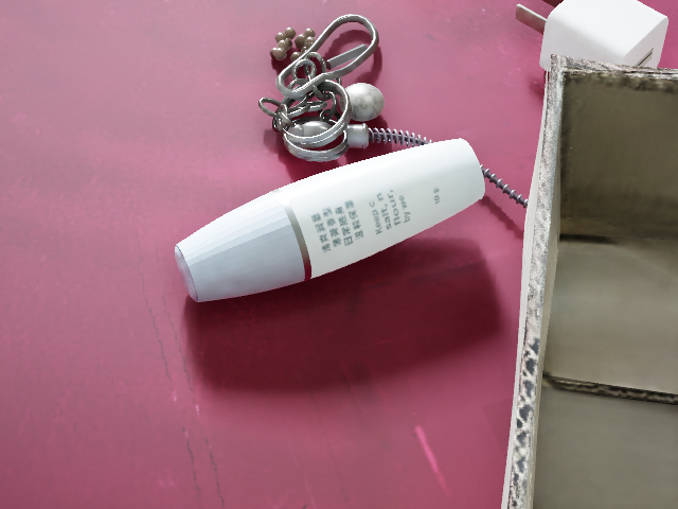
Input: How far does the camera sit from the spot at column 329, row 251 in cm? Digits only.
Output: 43.9
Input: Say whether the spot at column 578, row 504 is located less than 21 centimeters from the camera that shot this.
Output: no
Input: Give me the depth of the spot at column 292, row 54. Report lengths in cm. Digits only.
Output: 50.6
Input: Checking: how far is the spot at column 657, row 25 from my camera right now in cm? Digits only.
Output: 48.6
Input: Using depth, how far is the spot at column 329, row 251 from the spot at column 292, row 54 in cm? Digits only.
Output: 9.2
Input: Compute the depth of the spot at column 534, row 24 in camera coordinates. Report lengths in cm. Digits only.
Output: 50.5
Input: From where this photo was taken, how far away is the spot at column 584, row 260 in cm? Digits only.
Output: 44.8
